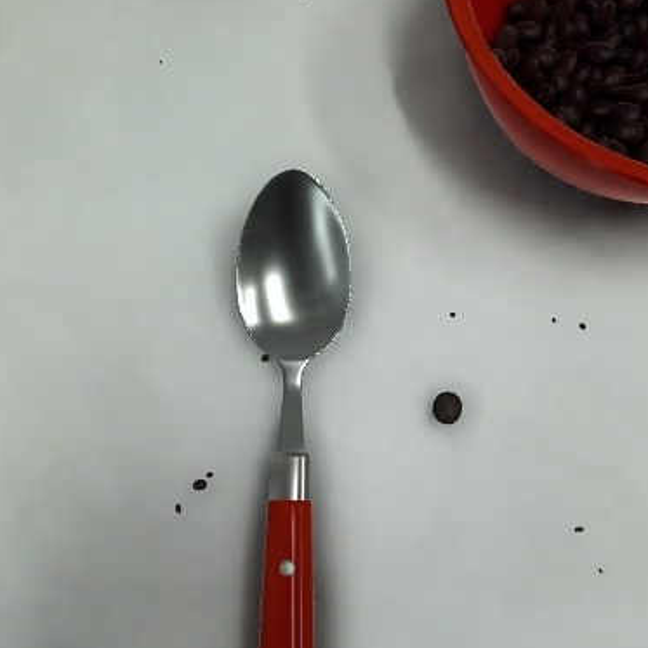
Range to the spoon seen at column 297, row 238 (inches)? Digits only.
Answer:
8.8
Is the spot at column 360, row 122 in front of the spot at column 612, row 647, as seen from the camera? (Y/N)
Answer:
N.
how far away is the spot at column 497, row 501 from the camera in this shot
Give it in inches. Digits only.
Answer:
8.2
What's the spatial distance between the spoon seen at column 297, row 238 and the spot at column 18, row 534 (inches)? Digits only.
Answer:
5.2
what depth is the spot at column 396, row 80 at
Give it in inches. Digits only.
Answer:
10.4
Can you tell me which is farther away, the spot at column 600, row 124 or the spot at column 18, row 534?
Answer:
spot at column 600, row 124
Is the spot at column 263, row 428 at less than 3 inches from the camera? (Y/N)
Answer:
N.
